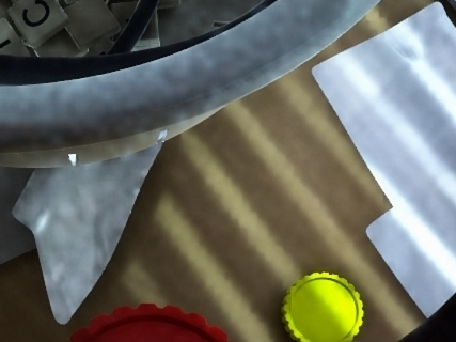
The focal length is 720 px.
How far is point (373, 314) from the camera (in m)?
0.308
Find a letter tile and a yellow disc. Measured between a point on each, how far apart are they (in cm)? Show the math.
Letter tile: at (43, 22), depth ≈ 29.0 cm
Yellow disc: at (314, 297), depth ≈ 30.2 cm
Difference in the image plane ≈ 15.7 cm
Depth difference = 30.2 - 29.0 = 1.2 cm
Total distance = √(difference in the image plane² + depth difference²) = √(15.7² + 1.2²) = 15.7 cm
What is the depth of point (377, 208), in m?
0.319
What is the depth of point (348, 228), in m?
0.316
